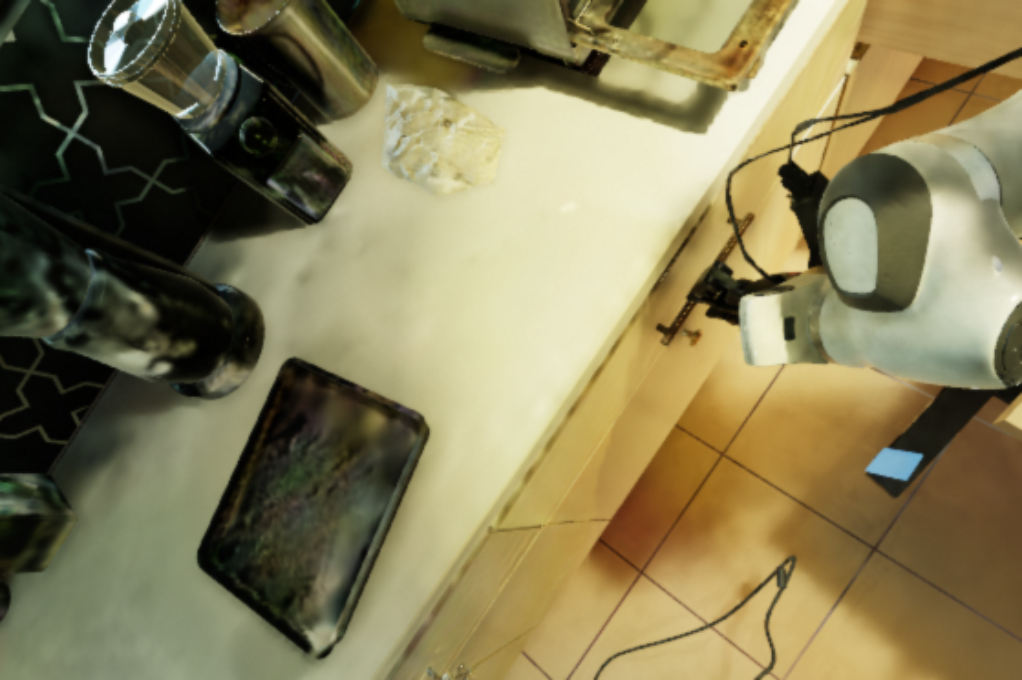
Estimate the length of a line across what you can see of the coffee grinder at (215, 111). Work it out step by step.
Actual size ≈ 11.0 cm
Endpoints: (194, 142), (248, 66)
Size in pixels = √((248 - 194)² + (142 - 66)²) = 93 px
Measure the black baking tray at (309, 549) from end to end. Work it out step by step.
Actual size ≈ 28.7 cm
Endpoints: (260, 615), (363, 387)
Size in pixels = √((363 - 260)² + (615 - 387)²) = 250 px
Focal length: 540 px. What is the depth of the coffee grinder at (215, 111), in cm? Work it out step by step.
Distance = focal length × actual size / size in pixels = 540 × 11.0 / 93 = 63.9 cm
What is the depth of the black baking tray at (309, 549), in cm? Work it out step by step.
Distance = focal length × actual size / size in pixels = 540 × 28.7 / 250 = 62.0 cm
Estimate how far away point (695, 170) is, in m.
0.582
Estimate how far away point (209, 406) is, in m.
0.772
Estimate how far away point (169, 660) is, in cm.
69.3
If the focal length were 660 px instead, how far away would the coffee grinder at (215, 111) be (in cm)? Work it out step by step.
Distance = focal length × actual size / size in pixels = 660 × 11.0 / 93 = 78.1 cm
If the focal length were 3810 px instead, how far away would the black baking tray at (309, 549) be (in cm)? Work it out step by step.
Distance = focal length × actual size / size in pixels = 3810 × 28.7 / 250 = 437.4 cm
